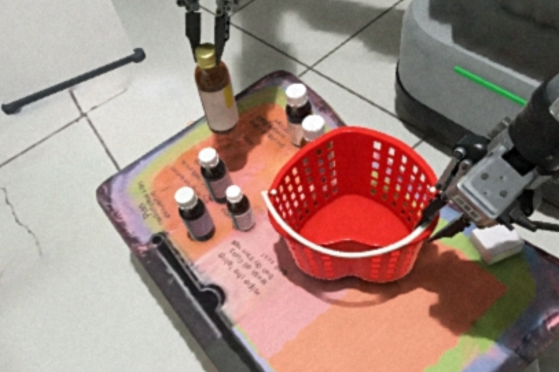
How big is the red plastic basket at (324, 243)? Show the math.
Actual span: about 22.2 cm
Edge pixels: (298, 266), (414, 150)
Span in pixels = sqrt((414 - 298)^2 + (266 - 150)^2) = 164 px
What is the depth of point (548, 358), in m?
0.779
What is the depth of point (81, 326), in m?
1.023
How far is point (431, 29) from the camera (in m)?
0.861
